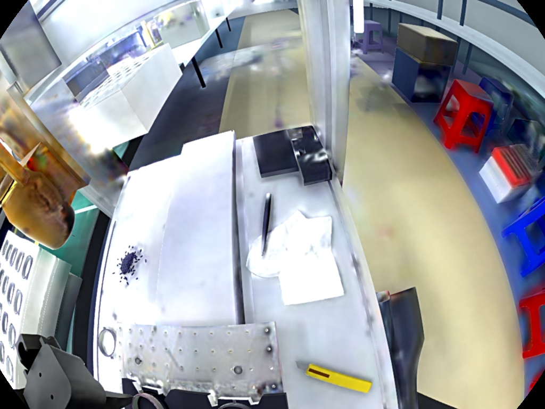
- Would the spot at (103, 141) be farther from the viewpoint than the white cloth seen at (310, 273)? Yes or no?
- Yes
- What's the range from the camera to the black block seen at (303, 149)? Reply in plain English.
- Along the camera's viewing axis, the black block seen at (303, 149) is 35.4 cm out.
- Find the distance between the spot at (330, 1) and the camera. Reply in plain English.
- Seen from the camera, the spot at (330, 1) lies at a depth of 14.6 cm.
